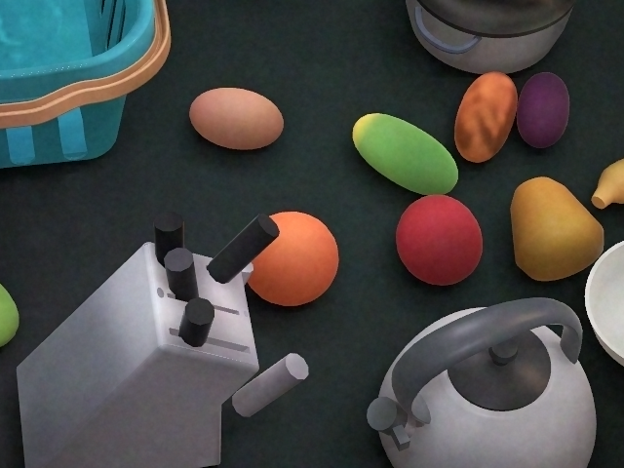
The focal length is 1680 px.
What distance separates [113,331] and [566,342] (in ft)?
0.824

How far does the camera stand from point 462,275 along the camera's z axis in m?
1.012

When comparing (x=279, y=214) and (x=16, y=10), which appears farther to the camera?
(x=16, y=10)

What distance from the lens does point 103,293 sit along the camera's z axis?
90.3 centimetres

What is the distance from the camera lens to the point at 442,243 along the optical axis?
1.002m

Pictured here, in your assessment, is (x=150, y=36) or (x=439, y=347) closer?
(x=439, y=347)

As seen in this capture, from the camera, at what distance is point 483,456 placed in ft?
2.988

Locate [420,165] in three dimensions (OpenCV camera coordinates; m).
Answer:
(0.068, -0.043, 1.052)

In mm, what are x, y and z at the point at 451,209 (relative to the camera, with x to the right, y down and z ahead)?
(85, -15, 1014)

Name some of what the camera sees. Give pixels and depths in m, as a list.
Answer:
- green vegetable [426, 157]: 1.052 m
- red tomato [452, 242]: 1.003 m
- purple vegetable [541, 103]: 1.084 m
- grey pot [507, 52]: 1.103 m
- yellow orange pepper [567, 248]: 1.002 m

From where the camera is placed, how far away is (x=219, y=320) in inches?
34.69

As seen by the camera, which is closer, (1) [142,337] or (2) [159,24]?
(1) [142,337]

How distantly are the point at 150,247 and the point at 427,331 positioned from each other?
0.176m

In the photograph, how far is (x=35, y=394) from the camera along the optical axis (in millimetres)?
936

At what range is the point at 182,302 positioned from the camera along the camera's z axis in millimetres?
871

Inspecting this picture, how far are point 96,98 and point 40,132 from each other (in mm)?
83

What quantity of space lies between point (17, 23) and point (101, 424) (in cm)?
36.5

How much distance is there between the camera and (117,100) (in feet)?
3.370
